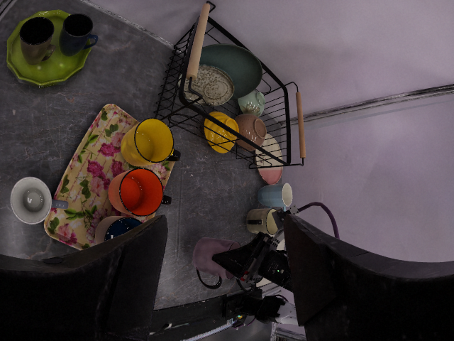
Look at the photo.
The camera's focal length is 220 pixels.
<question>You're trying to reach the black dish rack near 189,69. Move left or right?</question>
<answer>left</answer>
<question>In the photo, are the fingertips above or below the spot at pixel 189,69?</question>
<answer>Below.</answer>
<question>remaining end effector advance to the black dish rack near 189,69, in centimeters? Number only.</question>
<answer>29.5</answer>
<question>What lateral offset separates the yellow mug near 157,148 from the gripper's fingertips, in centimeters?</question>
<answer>left 15.4</answer>
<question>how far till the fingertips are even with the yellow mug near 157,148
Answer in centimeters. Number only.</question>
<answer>30.0</answer>
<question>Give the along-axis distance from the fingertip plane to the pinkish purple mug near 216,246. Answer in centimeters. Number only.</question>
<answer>14.2</answer>
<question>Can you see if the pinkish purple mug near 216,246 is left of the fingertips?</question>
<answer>Yep.</answer>
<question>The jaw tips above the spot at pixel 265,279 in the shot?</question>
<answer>Yep.</answer>
